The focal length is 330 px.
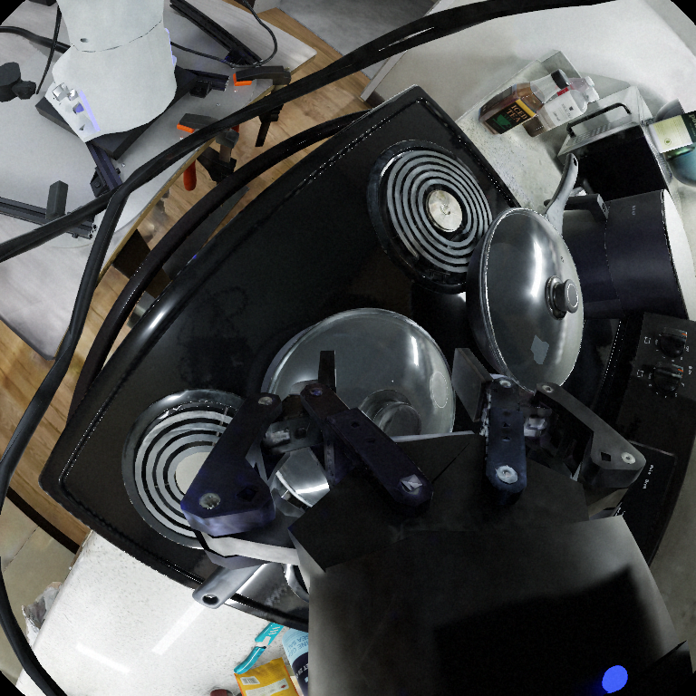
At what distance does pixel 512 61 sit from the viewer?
2.551 feet

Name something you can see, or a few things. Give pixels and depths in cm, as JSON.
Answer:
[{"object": "tea bottle", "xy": [509, 108], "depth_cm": 45.2}, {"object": "black oven door handle", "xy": [227, 191], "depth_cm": 36.6}, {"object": "frying pan", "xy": [471, 305], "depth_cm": 38.3}, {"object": "glass lid", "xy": [539, 341], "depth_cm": 37.1}]

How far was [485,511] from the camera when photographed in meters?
0.070

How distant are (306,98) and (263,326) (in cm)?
151.6

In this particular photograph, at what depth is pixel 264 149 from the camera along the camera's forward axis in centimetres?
119.6

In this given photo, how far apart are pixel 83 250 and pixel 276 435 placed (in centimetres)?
41.0

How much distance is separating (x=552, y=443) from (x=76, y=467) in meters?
0.405

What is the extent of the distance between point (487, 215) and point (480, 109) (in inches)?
12.31

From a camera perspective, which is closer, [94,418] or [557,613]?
[557,613]

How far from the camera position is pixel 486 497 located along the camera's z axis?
73 mm

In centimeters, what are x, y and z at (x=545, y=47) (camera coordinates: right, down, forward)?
(69.2, -105.5, 64.5)

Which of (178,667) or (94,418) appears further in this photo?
(178,667)

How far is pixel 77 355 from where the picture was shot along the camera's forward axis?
929mm

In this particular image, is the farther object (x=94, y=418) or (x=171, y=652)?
(x=171, y=652)

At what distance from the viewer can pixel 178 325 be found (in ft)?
0.964

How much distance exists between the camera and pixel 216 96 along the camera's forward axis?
366 mm

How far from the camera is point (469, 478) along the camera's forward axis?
0.079m

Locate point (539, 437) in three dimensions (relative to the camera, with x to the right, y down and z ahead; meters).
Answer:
(0.083, 0.039, 0.122)
